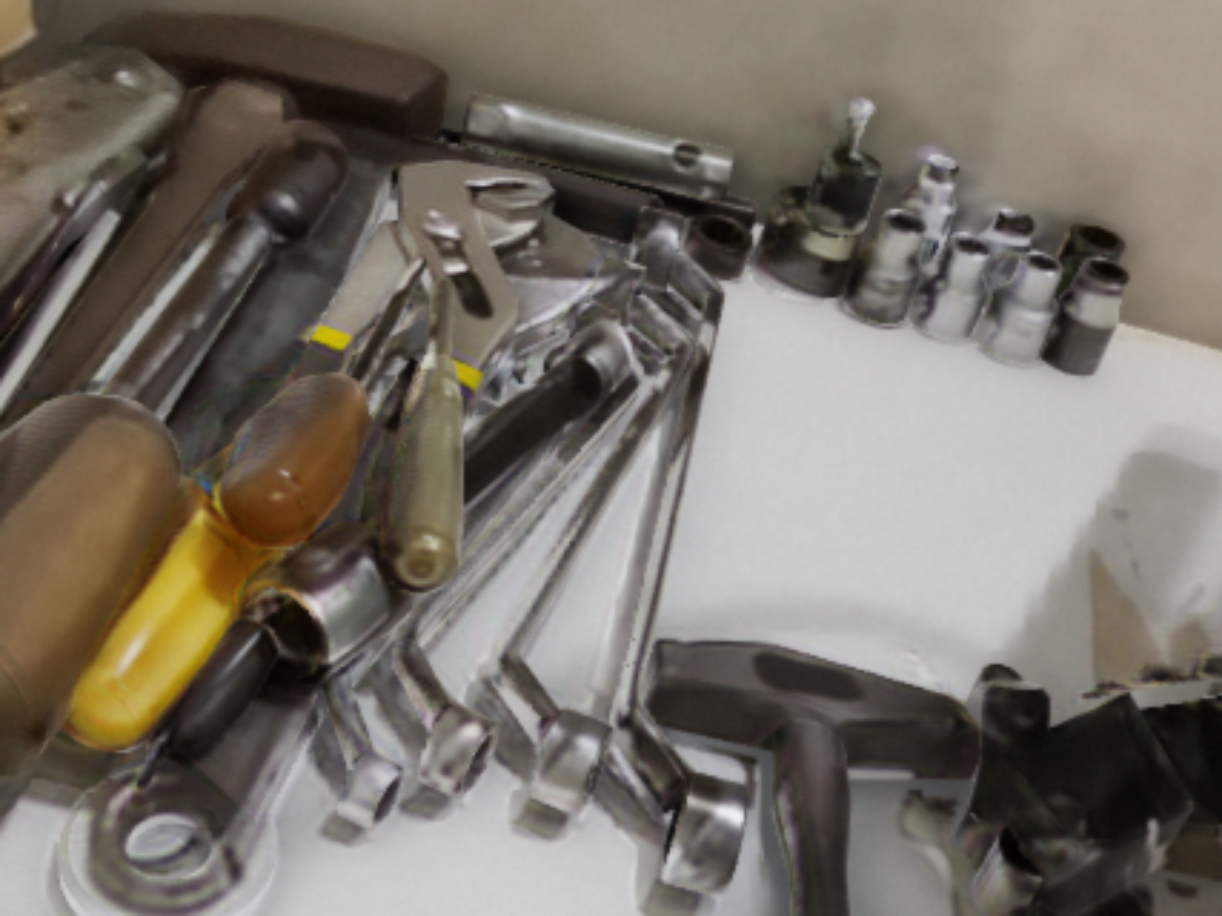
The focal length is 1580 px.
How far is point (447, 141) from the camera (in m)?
0.583
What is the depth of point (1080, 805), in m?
0.350
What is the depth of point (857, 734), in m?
0.378
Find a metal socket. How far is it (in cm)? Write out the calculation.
Pixel: (1094, 307)
Opposite edges: (1070, 374), (1102, 258)
Span in pixels = √((1102 - 1070)² + (374 - 258)²) = 120 px
Real span ≈ 4.3 cm
Distance from the camera = focal length · real span / span in pixels = 1580 · 4.3 / 120 = 56.6 cm
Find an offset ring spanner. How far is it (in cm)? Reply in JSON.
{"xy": [376, 780], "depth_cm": 34.2}
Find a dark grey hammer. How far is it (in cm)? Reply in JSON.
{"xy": [817, 725], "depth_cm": 38.0}
